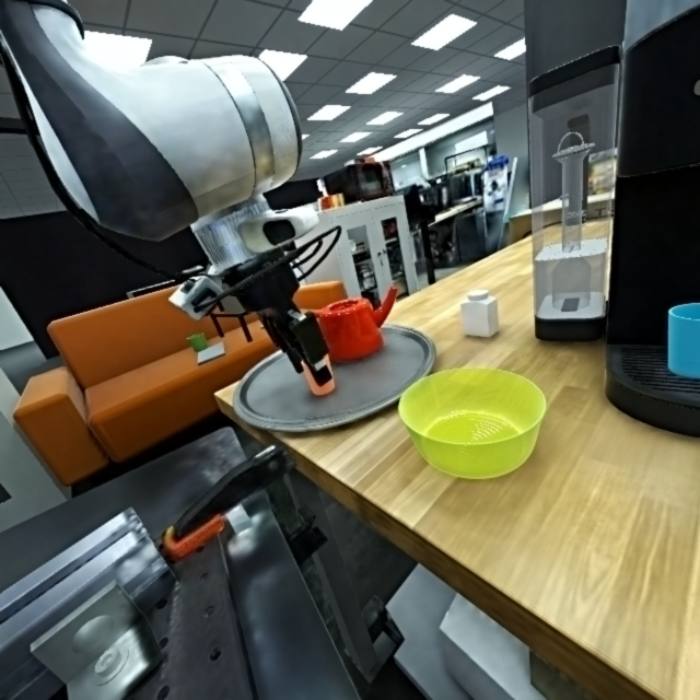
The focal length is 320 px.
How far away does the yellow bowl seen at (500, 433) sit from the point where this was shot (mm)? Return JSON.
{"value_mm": 297}

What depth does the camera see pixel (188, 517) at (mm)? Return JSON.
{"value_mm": 236}

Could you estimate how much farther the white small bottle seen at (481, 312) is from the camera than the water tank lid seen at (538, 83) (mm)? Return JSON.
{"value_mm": 152}

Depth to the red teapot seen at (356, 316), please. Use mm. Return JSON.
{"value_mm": 513}

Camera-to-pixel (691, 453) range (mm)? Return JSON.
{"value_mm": 236}

